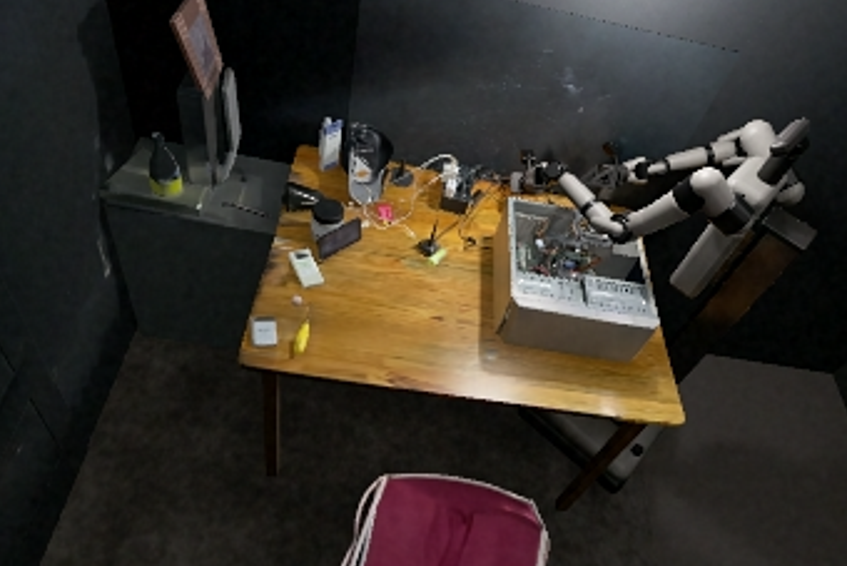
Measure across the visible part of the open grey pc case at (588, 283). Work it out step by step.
Actual size ≈ 46.3 cm
Opposite edges: (493, 268), (652, 294)
Size in the image = √((652 − 493)² + (294 − 268)²) = 161 px
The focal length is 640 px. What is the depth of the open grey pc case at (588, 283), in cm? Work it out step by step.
Depth = focal length × actual size ÷ size in the image = 640 × 46.3 ÷ 161 = 184.0 cm
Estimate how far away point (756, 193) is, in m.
1.627
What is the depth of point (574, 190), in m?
1.878
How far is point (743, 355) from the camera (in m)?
3.037
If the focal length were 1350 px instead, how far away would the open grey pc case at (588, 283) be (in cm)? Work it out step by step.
Depth = focal length × actual size ÷ size in the image = 1350 × 46.3 ÷ 161 = 388.2 cm
